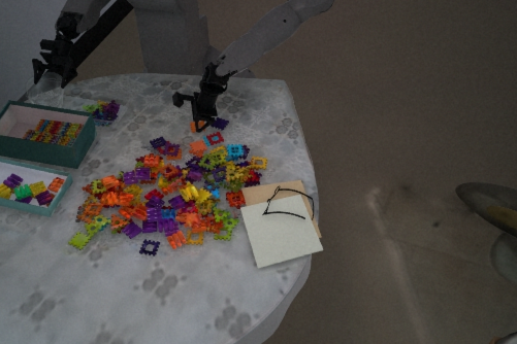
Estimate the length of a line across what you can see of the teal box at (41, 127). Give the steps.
Actual size ≈ 18.4 cm
Edges: (36, 161), (45, 106)
Size in pixels = √((45 − 36)² + (161 − 106)²) = 56 px
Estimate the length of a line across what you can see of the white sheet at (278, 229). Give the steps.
Actual size ≈ 18.6 cm
Edges: (248, 238), (311, 220)
Size in pixels = √((311 − 248)² + (238 − 220)²) = 66 px
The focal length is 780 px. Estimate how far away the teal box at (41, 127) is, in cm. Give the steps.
Depth = focal length × actual size / size in pixels = 780 × 18.4 / 56 = 256.3 cm
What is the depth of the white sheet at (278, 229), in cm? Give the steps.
Depth = focal length × actual size / size in pixels = 780 × 18.6 / 66 = 219.8 cm
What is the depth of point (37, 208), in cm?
225.0
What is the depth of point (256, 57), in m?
2.37
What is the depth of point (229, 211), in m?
2.25
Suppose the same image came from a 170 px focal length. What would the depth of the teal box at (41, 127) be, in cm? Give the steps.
Depth = focal length × actual size / size in pixels = 170 × 18.4 / 56 = 55.9 cm
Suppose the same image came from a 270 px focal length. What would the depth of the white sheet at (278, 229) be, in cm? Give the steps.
Depth = focal length × actual size / size in pixels = 270 × 18.6 / 66 = 76.1 cm
